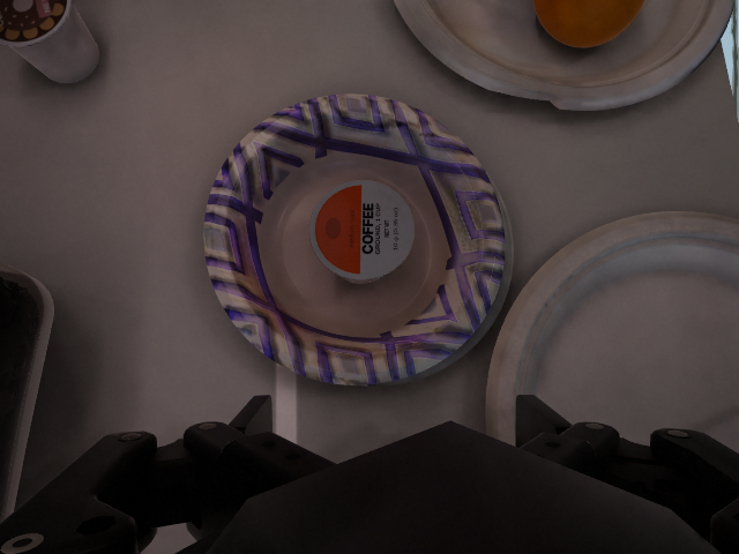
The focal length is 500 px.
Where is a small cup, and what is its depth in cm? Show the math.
Pixel: (352, 242)
Opposite edges: (314, 253), (409, 206)
Size in the image = √((409 - 314)² + (253 - 206)²) = 106 px
Physical size ≈ 5.0 cm
Distance = focal length × physical size / size in the image = 500 × 5.0 / 106 = 23.6 cm
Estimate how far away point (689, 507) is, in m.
0.118
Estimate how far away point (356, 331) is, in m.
0.265
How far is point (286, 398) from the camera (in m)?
0.262
